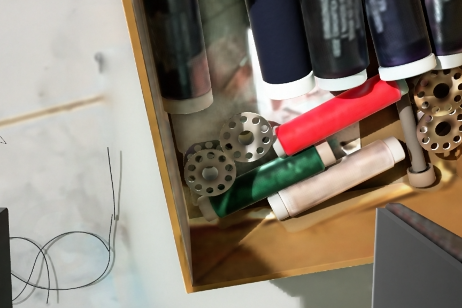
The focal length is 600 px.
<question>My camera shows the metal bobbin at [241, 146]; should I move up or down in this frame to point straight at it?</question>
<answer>Up, in its own frame.</answer>
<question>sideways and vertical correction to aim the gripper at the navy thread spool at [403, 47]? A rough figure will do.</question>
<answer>Needs 7 cm to the right and 5 cm up to point at the navy thread spool at [403, 47].</answer>
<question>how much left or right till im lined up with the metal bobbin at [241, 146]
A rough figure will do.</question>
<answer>Something like 2 cm to the right.</answer>
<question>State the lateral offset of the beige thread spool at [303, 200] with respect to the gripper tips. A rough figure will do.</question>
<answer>Just about 5 cm to the right.</answer>
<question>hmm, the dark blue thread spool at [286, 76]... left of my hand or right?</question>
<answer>right</answer>
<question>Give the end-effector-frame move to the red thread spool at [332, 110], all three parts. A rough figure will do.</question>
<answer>Head 5 cm to the right, 3 cm up and 9 cm forward.</answer>
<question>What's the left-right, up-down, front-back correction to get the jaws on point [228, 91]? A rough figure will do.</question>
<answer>About 2 cm to the right, 4 cm up and 9 cm forward.</answer>
